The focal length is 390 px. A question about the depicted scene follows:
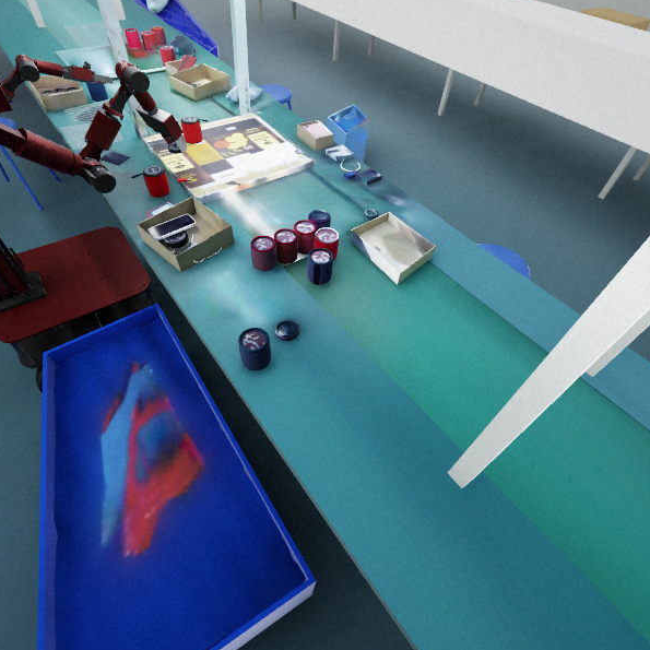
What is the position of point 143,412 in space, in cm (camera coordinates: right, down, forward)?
(-64.6, 31.1, 141.5)

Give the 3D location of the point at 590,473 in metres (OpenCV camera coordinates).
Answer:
(0.598, 0.334, 0.890)

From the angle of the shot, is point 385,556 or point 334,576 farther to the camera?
point 334,576

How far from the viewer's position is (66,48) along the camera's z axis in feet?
7.740

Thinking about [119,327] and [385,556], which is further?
[119,327]

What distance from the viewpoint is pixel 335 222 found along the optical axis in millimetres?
1423

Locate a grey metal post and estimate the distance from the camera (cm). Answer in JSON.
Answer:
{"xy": [107, 16], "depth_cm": 136.4}

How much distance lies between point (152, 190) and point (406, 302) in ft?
3.280

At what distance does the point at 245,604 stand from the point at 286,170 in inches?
57.79

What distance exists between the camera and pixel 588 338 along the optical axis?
1.519ft

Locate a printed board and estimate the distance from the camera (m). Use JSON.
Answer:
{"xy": [240, 166], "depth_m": 1.574}

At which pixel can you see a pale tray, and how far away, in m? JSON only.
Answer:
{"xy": [391, 248], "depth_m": 1.340}

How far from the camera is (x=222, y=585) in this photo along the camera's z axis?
3.609 feet

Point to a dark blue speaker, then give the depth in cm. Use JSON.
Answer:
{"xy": [251, 339], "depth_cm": 96.2}

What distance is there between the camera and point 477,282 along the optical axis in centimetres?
126.2

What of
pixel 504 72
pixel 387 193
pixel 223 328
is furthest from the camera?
pixel 387 193

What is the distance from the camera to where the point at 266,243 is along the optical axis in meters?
1.192

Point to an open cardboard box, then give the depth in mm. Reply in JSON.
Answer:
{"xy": [198, 78], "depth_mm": 2144}

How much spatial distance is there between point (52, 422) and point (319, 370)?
39.11 inches

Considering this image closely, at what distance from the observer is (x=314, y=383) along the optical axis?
3.252 feet

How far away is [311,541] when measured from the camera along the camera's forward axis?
1442 millimetres

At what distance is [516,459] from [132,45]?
2.940 metres

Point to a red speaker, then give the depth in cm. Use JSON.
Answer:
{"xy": [261, 253], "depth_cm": 117.1}
